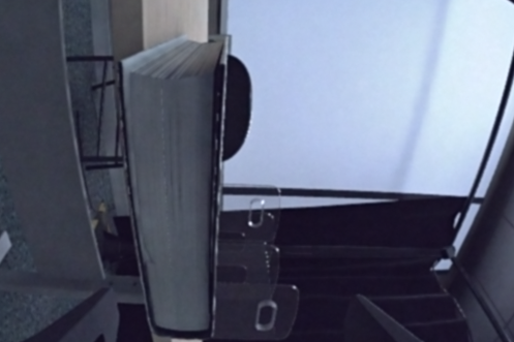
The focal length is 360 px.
The white hardcover book at column 184, row 166 is approximately 0.039 m in width.
The range from the camera to the white hardcover book at column 184, row 166 is 0.148 m.
